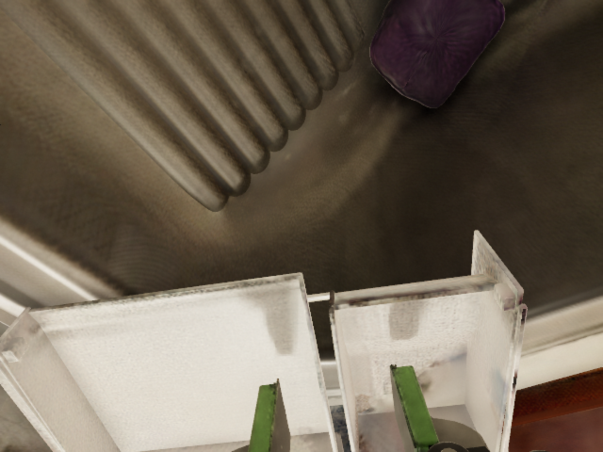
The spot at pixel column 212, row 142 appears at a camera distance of 22cm.
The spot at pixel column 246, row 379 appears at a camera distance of 18cm.
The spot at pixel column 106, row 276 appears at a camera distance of 17cm.
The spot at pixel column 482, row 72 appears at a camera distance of 28cm.
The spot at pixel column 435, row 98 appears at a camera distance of 27cm.
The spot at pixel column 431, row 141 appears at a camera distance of 27cm.
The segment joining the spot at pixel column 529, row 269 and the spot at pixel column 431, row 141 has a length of 11cm.
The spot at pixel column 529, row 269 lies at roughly 18cm from the camera.
